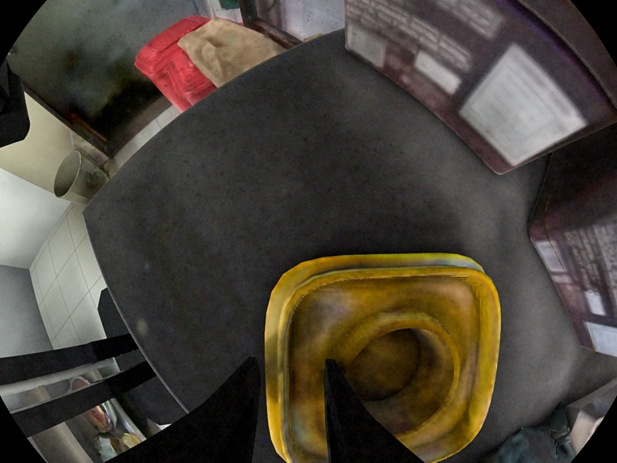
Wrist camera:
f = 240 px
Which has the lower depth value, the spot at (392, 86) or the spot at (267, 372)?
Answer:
spot at (267, 372)
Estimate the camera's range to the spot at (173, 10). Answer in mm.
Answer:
715
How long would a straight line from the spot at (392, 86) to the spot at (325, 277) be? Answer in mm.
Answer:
145
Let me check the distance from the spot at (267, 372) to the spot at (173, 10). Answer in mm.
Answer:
1499
